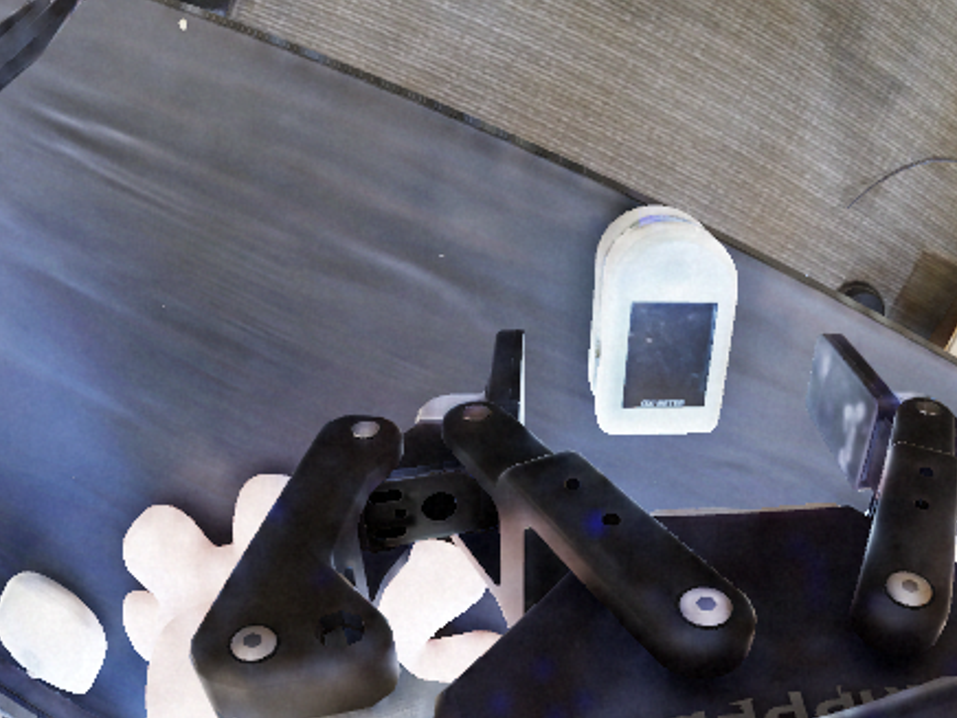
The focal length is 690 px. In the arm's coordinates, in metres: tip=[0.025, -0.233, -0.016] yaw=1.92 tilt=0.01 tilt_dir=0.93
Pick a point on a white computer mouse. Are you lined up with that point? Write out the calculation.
White computer mouse: at (42, 622)
Where the gripper would land: (661, 336)
Error right in the picture ~ -0.274 m
Error up in the picture ~ -0.168 m
Picture right, in the arm's axes = (cos(yaw), sin(yaw)) = (cos(1.92), sin(1.92)) = (-0.342, 0.940)
Picture up, in the arm's axes = (-sin(yaw), cos(yaw)) = (-0.940, -0.342)
Move = error right * picture right + error up * picture up = -0.274 * (-0.342, 0.940) + (-0.168) * (-0.940, -0.342) = (0.252, -0.200) m
Goal = tip + move = (0.025, -0.233) + (0.252, -0.200) = (0.277, -0.433) m
Distance to move = sqrt(0.252**2 + (-0.200)**2) = 0.322 m
Lined up (within 0.02 m)? 0.322 >= 0.02, so no
